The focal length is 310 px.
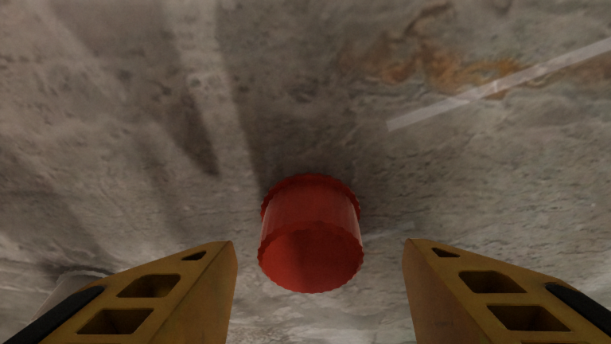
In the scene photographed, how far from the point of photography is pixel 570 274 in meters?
0.118

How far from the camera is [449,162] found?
0.091 metres

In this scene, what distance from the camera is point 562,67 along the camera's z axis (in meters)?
0.075

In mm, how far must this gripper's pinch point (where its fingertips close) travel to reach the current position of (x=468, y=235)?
53

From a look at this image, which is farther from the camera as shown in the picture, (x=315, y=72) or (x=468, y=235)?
(x=468, y=235)

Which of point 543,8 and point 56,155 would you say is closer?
point 543,8

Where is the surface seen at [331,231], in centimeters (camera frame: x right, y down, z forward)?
(0.7, 1.5, 7.8)

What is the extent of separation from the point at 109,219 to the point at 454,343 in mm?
108

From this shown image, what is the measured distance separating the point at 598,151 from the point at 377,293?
0.087m

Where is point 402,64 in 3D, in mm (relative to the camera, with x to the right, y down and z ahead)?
(24, -26, 75)

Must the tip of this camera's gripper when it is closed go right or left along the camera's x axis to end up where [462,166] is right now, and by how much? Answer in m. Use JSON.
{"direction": "right", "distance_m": 0.042}

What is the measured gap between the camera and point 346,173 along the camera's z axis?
0.307 feet

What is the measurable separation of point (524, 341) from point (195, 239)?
96 millimetres

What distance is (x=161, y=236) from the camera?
0.110 metres

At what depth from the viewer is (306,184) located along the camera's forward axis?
0.092m

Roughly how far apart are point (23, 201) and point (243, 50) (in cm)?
9.1

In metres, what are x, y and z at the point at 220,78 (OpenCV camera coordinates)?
(-0.021, -0.024, 0.078)

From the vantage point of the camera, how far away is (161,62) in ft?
0.249

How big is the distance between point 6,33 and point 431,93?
0.103 m

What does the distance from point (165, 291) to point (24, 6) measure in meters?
0.073

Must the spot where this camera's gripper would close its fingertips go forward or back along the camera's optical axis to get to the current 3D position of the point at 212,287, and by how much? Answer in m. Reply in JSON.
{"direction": "back", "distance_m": 0.021}

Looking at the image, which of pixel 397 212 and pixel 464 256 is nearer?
pixel 464 256

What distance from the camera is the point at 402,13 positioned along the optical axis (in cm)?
6.9

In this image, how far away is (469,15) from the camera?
6.9 centimetres

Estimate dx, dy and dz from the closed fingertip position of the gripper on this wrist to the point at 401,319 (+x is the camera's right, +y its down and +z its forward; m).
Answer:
(0.038, 0.041, 0.036)
